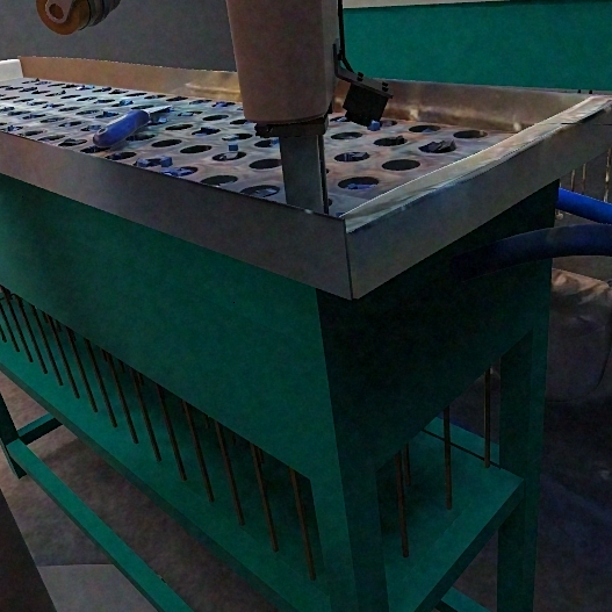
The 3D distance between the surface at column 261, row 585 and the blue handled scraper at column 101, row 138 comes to five hundred six millimetres.
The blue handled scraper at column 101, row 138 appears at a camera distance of six hundred eighty-five millimetres.
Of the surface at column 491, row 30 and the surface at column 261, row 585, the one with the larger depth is the surface at column 491, row 30.
